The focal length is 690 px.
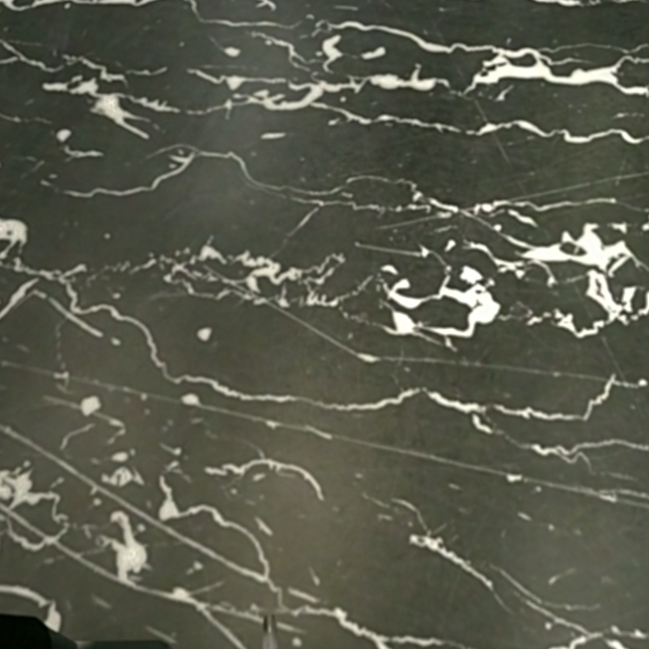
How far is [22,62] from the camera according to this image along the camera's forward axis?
332 millimetres

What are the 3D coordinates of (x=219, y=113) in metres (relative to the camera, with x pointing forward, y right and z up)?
(0.315, -0.048, 0.096)

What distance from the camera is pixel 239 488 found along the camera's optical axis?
0.230 m

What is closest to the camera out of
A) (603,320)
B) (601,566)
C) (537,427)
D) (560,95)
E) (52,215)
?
(601,566)

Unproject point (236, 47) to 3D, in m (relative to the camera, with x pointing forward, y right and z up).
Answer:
(0.337, -0.043, 0.135)

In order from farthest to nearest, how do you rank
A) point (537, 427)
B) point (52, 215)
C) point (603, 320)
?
point (52, 215), point (603, 320), point (537, 427)

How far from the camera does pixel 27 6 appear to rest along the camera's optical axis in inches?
13.90

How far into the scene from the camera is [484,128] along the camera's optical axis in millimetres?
311

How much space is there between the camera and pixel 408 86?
1.061 feet

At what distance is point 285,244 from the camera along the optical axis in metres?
0.279

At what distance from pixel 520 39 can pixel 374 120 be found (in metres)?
0.087

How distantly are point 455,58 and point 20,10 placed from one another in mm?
224

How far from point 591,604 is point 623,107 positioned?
0.695 feet

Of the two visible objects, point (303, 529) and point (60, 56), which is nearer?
point (303, 529)

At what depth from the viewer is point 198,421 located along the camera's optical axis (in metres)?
0.241

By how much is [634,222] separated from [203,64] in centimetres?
20.4

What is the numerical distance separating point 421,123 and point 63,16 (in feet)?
0.637

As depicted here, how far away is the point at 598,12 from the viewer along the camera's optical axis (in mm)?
348

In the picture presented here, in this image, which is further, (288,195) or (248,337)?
(288,195)

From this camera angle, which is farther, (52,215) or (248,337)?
(52,215)

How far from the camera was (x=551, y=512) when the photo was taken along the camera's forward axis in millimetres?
228

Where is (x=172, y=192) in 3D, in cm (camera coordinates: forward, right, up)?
(29.2, -6.5, 5.6)
